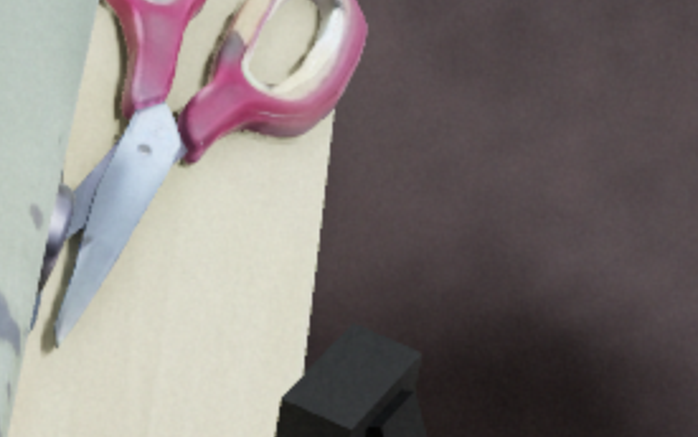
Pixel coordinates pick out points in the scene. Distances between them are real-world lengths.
The distance of the spot at pixel <407, 372> from the spot at pixel <242, 77> is about 0.3 m.
Measured from the camera, the spot at pixel <407, 372> is 1.6 m away.
Between the spot at pixel <392, 367> and the pink handled scissors at <336, 57>, the one more in the foreground is the spot at pixel <392, 367>.
A string stretched from the pink handled scissors at <336, 57> to the spot at pixel <392, 367> would measure 0.4 m.
Along the camera's viewing axis, the spot at pixel <16, 336> is 1.5 m out.
